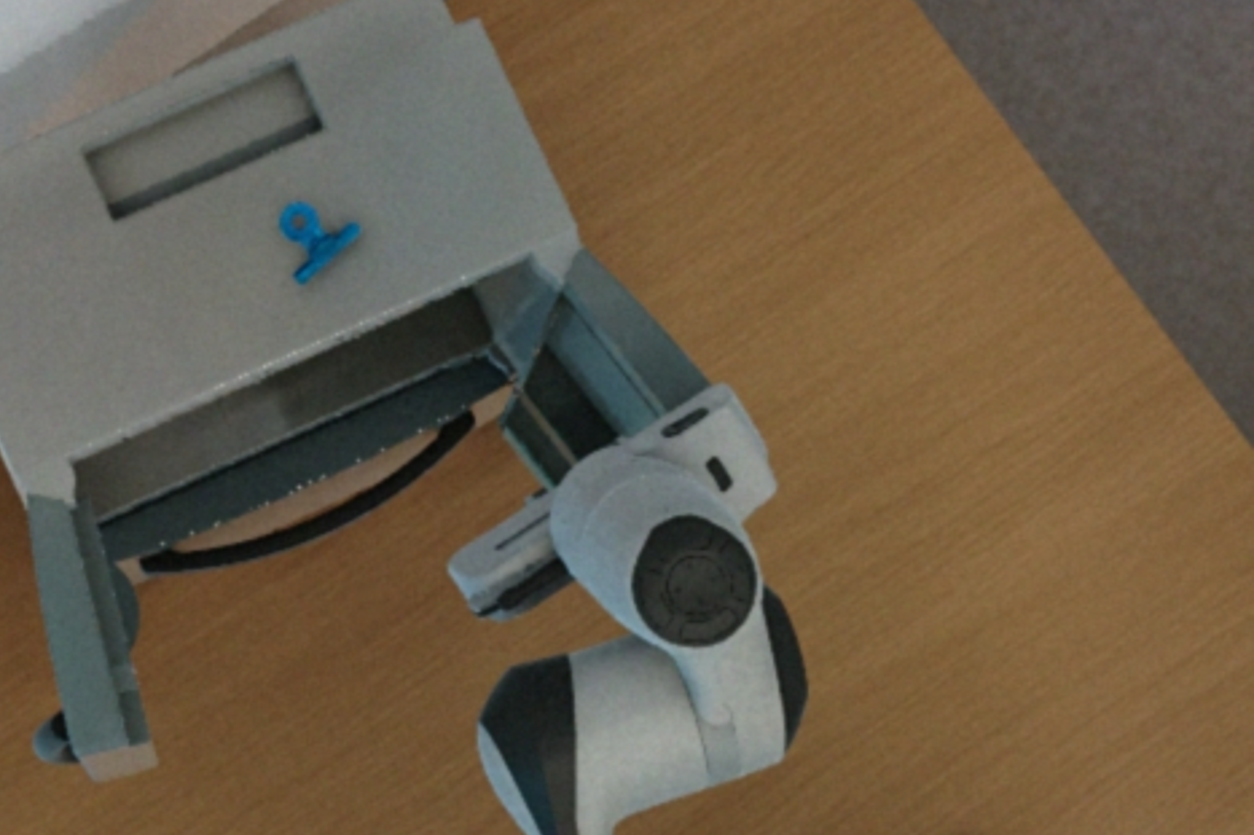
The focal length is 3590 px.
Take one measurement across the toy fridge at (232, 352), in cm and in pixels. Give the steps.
Physical size ≈ 38.5 cm
Edges: (19, 488), (542, 155)
Size in pixels = √((542 - 19)² + (488 - 155)²) = 620 px
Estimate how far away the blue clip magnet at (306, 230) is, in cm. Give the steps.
Physical size ≈ 4.4 cm
Edges: (285, 207), (331, 257)
Size in pixels = √((331 - 285)² + (257 - 207)²) = 68 px
Depth = focal length × physical size / size in pixels = 3590 × 4.4 / 68 = 232.3 cm
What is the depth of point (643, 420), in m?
2.289
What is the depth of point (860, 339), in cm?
281.5
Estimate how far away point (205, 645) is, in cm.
275.7
